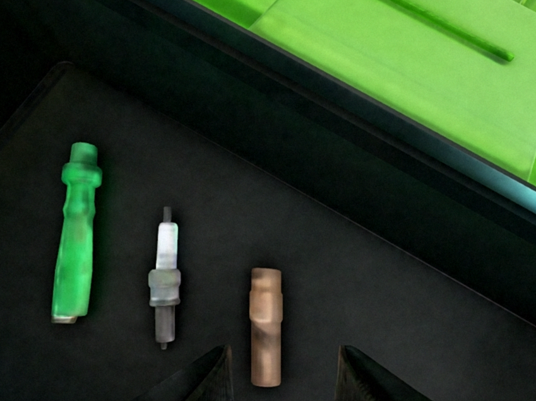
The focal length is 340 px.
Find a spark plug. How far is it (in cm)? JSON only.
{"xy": [165, 326], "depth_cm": 16.6}
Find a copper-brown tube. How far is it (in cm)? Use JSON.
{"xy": [262, 280], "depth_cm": 16.5}
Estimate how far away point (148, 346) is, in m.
0.172
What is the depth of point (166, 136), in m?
0.194
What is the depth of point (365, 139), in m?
0.112
